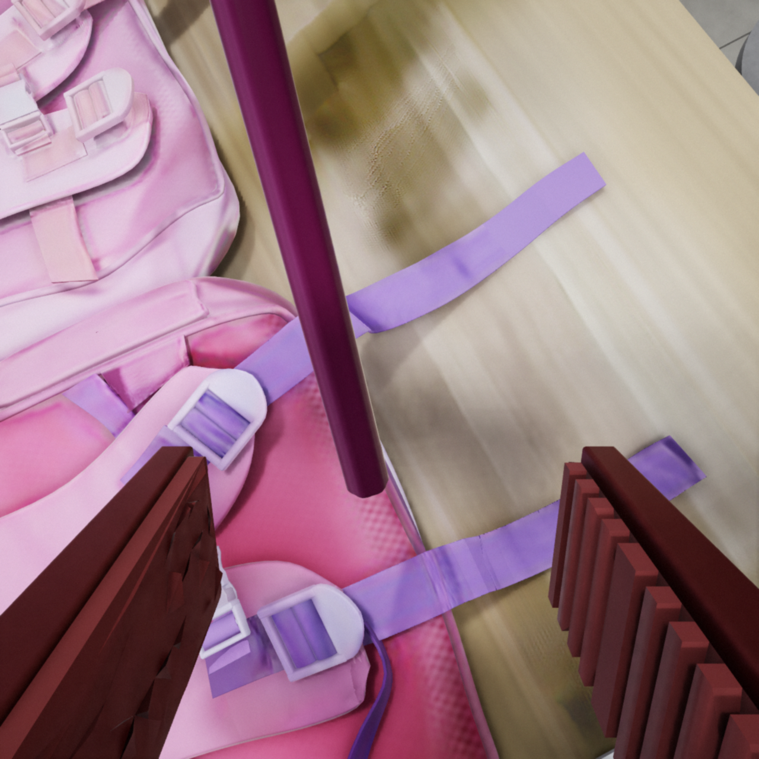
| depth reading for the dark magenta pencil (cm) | 8.3 |
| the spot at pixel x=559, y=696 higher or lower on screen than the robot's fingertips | lower |
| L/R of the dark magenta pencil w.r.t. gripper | left |
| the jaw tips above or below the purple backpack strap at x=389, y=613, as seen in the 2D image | above |
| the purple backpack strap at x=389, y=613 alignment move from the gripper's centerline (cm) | 0.3 to the right and 12.7 down |
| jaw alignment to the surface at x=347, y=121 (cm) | 2.1 to the left and 7.8 up |
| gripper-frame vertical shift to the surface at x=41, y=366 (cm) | 4.1 down |
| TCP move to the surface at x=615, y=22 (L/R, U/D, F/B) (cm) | 14.6 to the right, 13.6 up and 34.2 forward |
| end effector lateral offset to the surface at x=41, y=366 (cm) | 16.3 to the left |
